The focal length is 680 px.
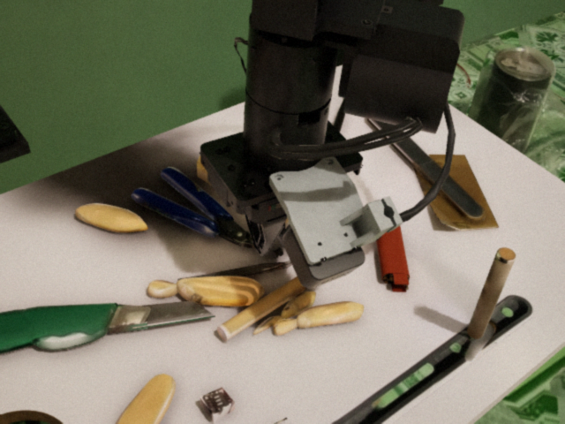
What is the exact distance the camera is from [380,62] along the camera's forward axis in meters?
0.394

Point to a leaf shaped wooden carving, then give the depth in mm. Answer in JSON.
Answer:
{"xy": [156, 397], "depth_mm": 448}

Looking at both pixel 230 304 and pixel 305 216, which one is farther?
pixel 230 304

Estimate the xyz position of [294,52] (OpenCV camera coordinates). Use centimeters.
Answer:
(0.7, -9.3, 39.5)

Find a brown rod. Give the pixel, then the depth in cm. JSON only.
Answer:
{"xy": [485, 296], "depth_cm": 46.9}

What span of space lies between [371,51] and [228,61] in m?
0.641

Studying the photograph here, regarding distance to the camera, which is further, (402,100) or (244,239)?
(244,239)

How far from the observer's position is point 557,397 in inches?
30.14

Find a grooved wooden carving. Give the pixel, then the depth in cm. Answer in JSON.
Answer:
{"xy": [214, 291], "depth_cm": 50.9}

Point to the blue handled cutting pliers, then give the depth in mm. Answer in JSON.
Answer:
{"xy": [223, 222], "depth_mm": 574}

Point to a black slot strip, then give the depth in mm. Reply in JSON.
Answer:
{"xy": [459, 348], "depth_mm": 500}

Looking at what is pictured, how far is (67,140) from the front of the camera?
0.936 metres

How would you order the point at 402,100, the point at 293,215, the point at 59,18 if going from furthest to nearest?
the point at 59,18
the point at 293,215
the point at 402,100

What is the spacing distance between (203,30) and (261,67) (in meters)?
0.569

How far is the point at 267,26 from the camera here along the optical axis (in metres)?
0.375

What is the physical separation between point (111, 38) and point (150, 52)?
6.2 cm

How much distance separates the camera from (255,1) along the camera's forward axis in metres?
0.367

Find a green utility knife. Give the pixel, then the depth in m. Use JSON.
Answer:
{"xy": [57, 323], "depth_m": 0.480}

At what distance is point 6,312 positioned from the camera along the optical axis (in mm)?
490

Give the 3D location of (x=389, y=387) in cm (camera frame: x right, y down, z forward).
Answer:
(7.5, 12.2, 47.4)

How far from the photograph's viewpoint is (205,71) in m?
0.994

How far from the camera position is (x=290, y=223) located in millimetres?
435

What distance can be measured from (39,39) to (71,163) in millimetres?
200
